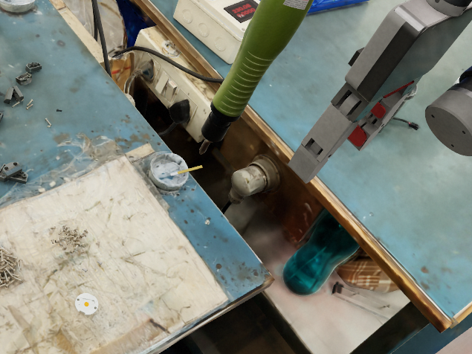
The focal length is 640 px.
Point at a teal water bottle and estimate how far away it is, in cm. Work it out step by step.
Location: (296, 276)
Edge pixels: (303, 246), (331, 273)
Size in the image = √((331 − 303)² + (273 − 246)²) = 39 px
Real size ≈ 7.3 cm
Distance = focal length × real size / size in the image = 640 × 7.3 / 39 = 119.8 cm
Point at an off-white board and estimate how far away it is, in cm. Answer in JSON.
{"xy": [163, 294], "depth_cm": 82.1}
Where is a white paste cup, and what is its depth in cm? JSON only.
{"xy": [165, 160], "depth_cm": 96.3}
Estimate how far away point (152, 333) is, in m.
0.783
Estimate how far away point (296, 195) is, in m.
1.126
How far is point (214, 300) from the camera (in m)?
0.837
